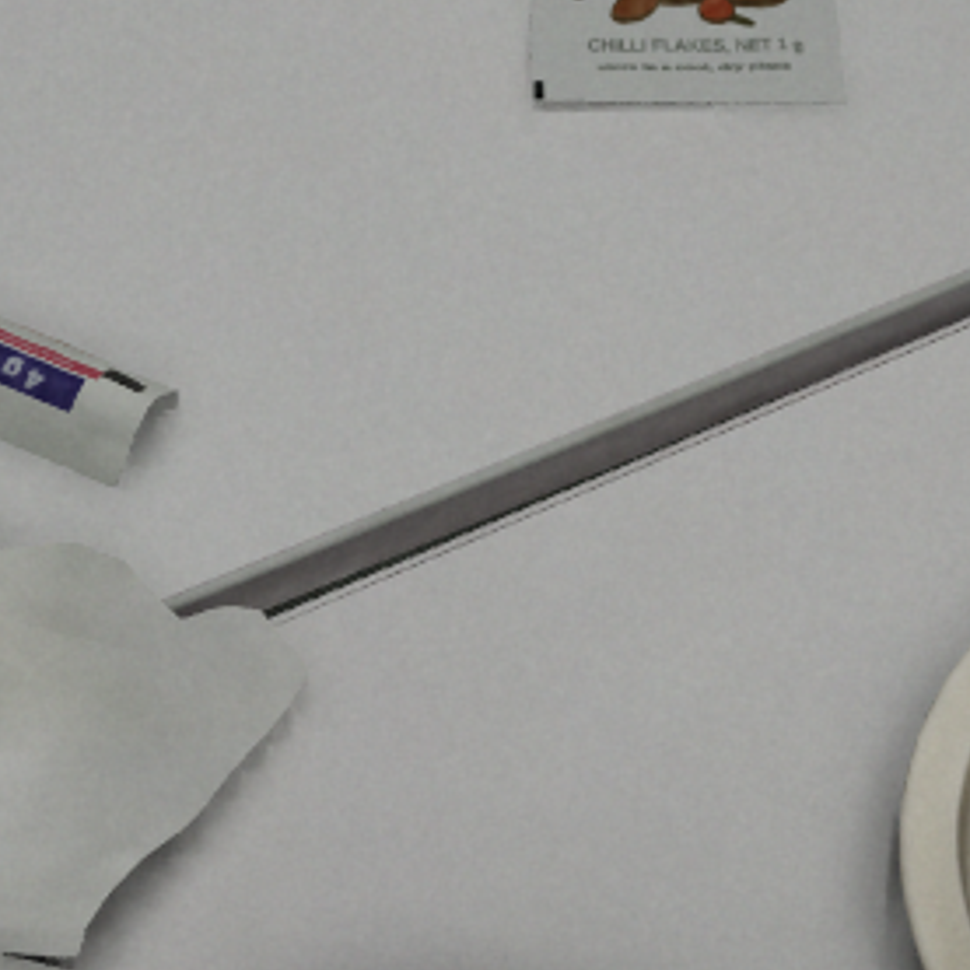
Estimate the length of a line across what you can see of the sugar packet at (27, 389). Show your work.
Real span ≈ 2.1 cm
Opposite edges: (6, 440), (50, 336)
Apparent span = √((50 − 6)² + (440 − 336)²) = 113 px
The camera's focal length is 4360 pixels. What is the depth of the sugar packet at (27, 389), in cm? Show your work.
Depth = focal length × real span ÷ apparent span = 4360 × 2.1 ÷ 113 = 81.0 cm
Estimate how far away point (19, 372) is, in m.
0.805
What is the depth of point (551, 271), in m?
0.830
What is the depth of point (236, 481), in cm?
80.2
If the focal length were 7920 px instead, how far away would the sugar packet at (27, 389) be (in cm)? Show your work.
Depth = focal length × real span ÷ apparent span = 7920 × 2.1 ÷ 113 = 147.2 cm
